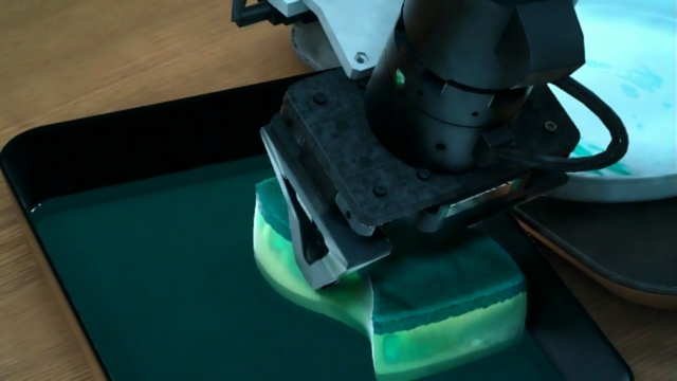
The 3D distance between pixel (96, 158) and pixel (410, 72) comes to 23cm.
Between pixel (650, 126) and pixel (496, 75), the one more in the foreground is pixel (496, 75).
Of pixel (96, 158) and pixel (511, 71), the more remote from the camera is pixel (96, 158).
Of pixel (410, 72) and pixel (670, 108), the one farther from the camera is pixel (670, 108).
The range from the camera to pixel (152, 140) is 119cm.
